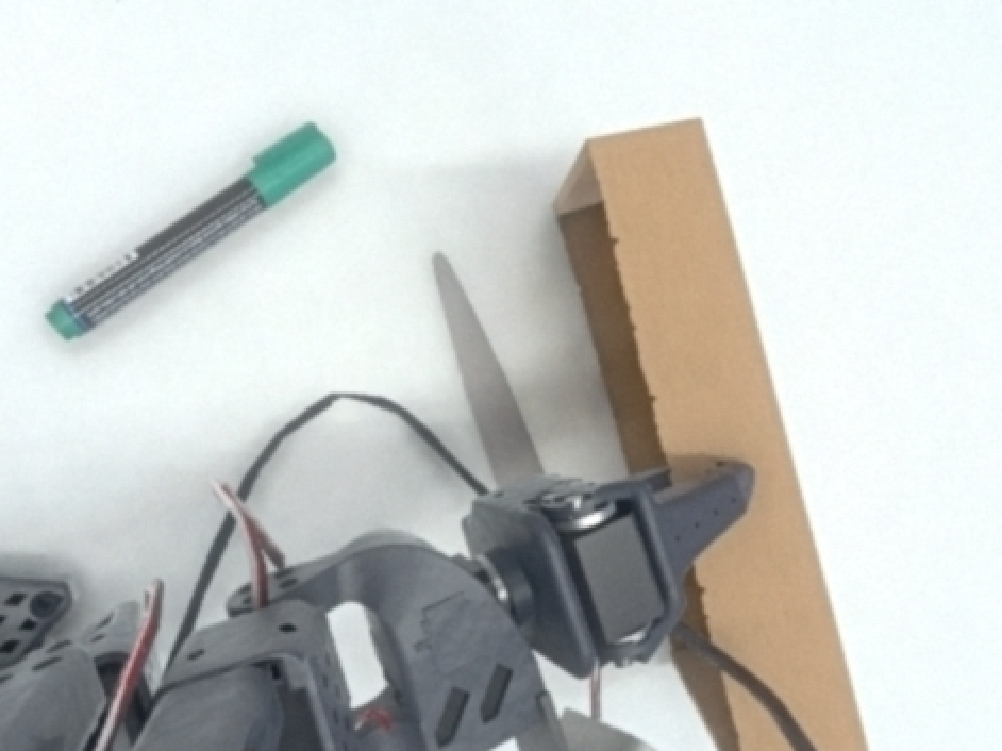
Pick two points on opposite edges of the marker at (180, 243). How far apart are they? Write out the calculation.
Physical size ≈ 9.5 cm
Endpoints: (55, 327), (259, 191)
Size in pixels = √((259 - 55)² + (327 - 191)²) = 245 px
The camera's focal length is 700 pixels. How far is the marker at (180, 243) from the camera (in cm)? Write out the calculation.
Distance from the camera = focal length · physical size / size in pixels = 700 · 9.5 / 245 = 27.1 cm
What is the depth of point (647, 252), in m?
0.247
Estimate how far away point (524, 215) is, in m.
0.361
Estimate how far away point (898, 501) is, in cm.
44.3
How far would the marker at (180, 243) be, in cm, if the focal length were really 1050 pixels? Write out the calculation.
Distance from the camera = focal length · physical size / size in pixels = 1050 · 9.5 / 245 = 40.7 cm
